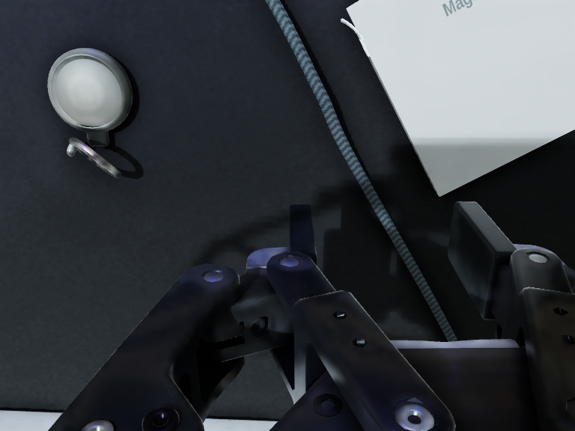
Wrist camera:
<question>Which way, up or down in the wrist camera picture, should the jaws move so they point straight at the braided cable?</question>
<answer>up</answer>
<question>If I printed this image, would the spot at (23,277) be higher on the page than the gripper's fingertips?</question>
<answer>No</answer>
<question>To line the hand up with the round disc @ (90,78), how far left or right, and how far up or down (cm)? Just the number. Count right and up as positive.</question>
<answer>-11.0, +4.1</answer>
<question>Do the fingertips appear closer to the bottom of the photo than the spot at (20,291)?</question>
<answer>No</answer>
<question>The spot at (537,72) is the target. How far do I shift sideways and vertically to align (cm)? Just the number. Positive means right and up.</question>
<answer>+6.7, +4.3</answer>
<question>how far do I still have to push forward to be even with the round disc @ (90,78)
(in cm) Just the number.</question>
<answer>4.9</answer>
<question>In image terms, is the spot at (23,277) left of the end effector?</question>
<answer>Yes</answer>
